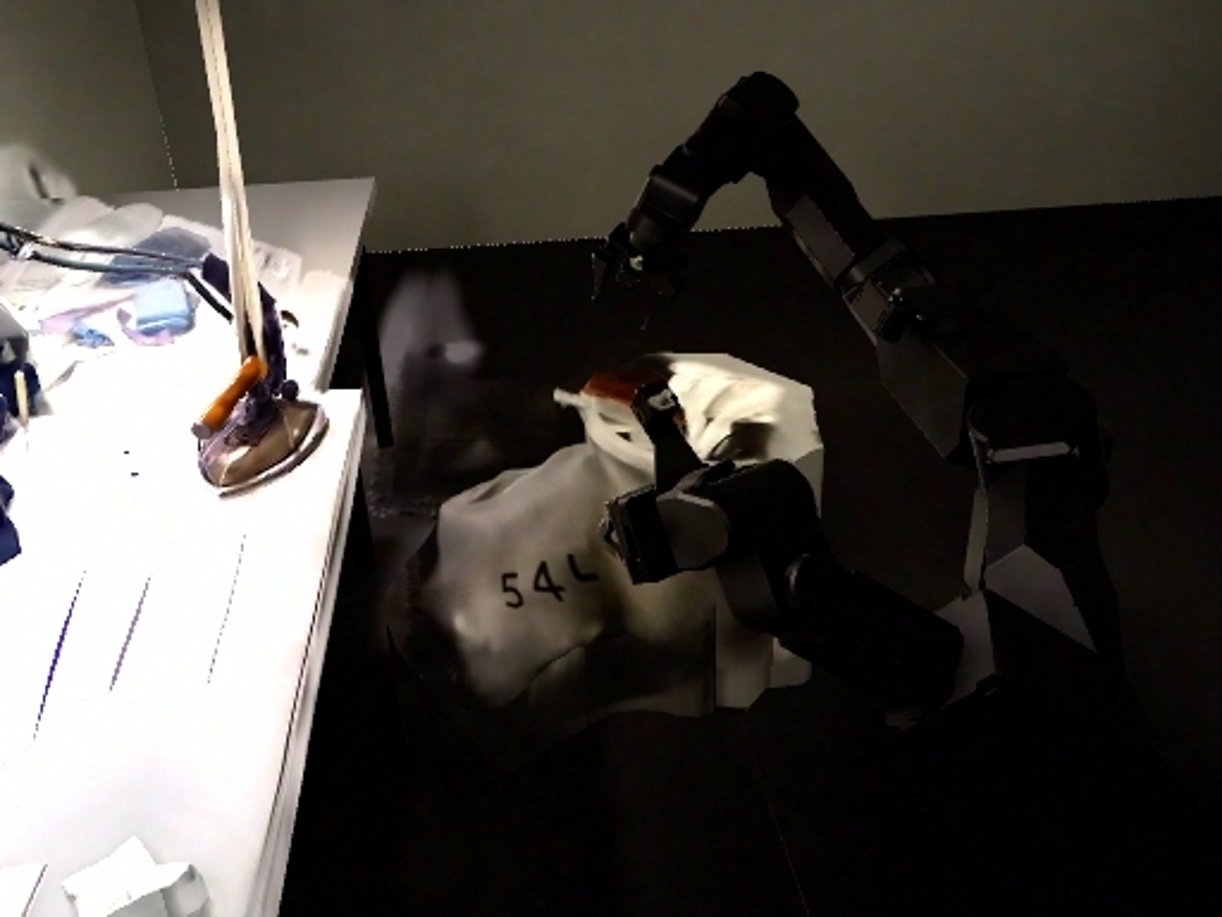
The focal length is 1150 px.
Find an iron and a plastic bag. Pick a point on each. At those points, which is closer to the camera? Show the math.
Iron: pixel (247, 426), depth ≈ 158.1 cm
Plastic bag: pixel (516, 579), depth ≈ 212.1 cm
Depths: 158.1 < 212.1
Answer: iron
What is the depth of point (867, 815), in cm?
165.8
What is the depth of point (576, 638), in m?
2.127
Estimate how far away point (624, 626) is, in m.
2.214
